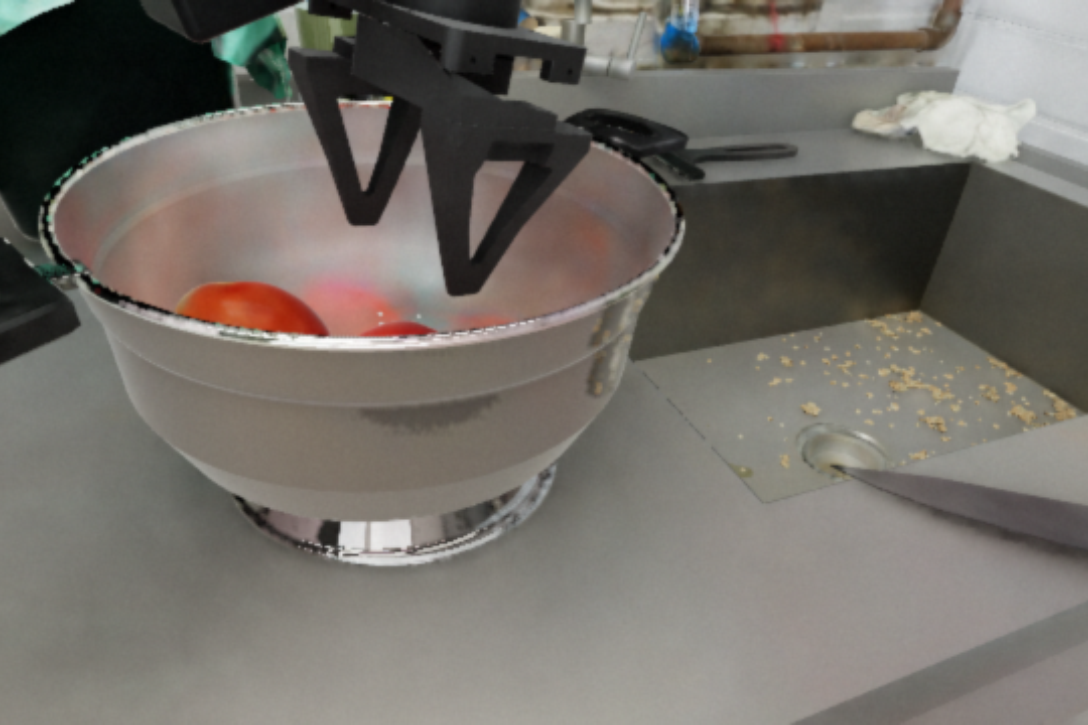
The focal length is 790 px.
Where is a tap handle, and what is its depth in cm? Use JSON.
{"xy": [625, 69], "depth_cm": 75.1}
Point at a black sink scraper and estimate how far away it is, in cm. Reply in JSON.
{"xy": [746, 152], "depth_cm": 83.9}
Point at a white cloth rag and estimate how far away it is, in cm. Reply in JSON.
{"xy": [994, 139], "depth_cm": 91.1}
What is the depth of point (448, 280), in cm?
31.2
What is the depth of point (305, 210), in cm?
41.6
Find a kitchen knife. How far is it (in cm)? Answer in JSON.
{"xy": [980, 500], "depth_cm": 38.4}
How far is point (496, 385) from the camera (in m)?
0.252
